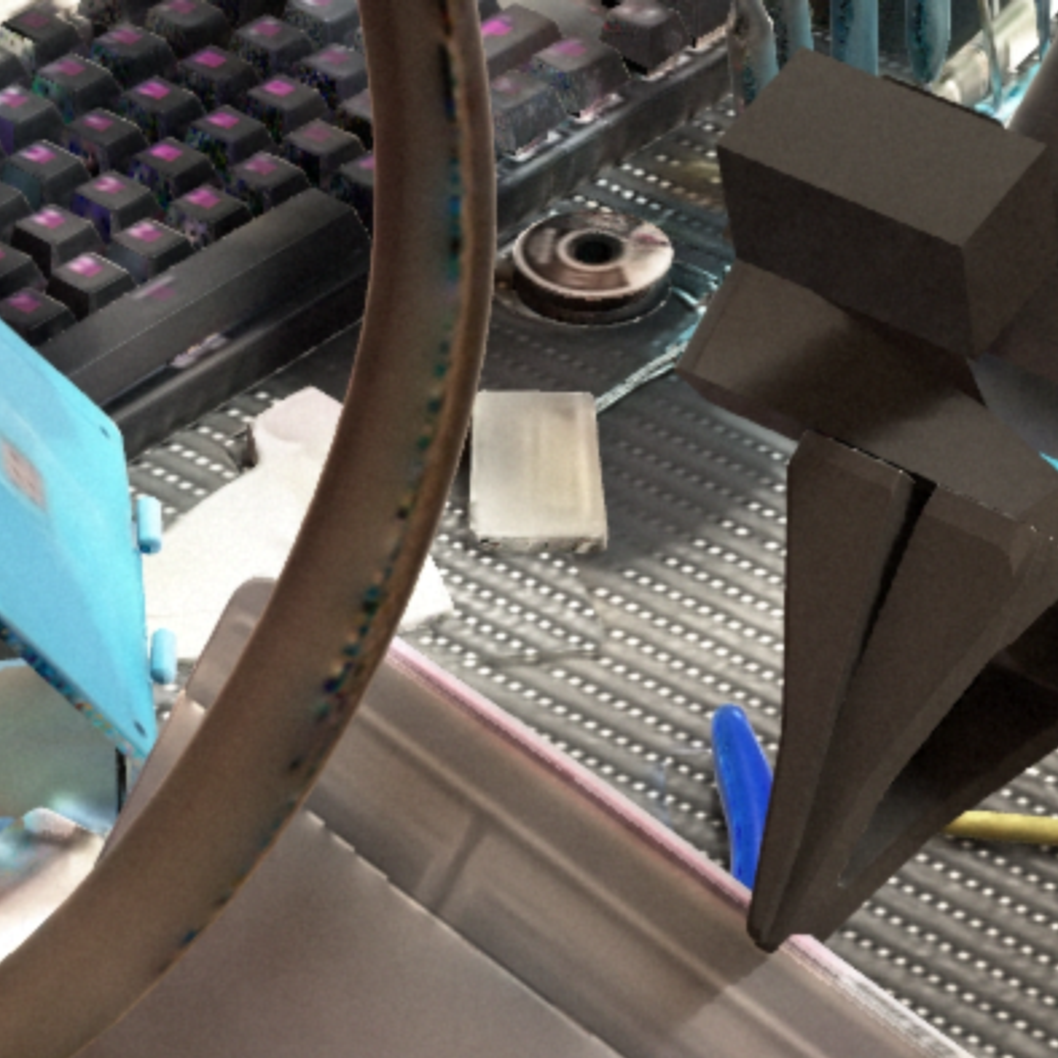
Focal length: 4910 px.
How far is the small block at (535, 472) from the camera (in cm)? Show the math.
True size ≈ 2.9 cm
Opposite edges: (469, 472), (601, 472)
Size in pixels = 601 − 469 = 132 px
Distance from the camera = focal length × true size / size in pixels = 4910 × 2.9 / 132 = 107.9 cm
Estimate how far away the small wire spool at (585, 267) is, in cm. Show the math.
True size ≈ 3.6 cm
Opposite edges: (516, 267), (671, 267)
Size in pixels = 671 − 516 = 155 px
Distance from the camera = focal length × true size / size in pixels = 4910 × 3.6 / 155 = 114.0 cm
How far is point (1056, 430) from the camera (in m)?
0.789
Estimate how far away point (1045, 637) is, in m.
0.780
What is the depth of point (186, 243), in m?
1.121
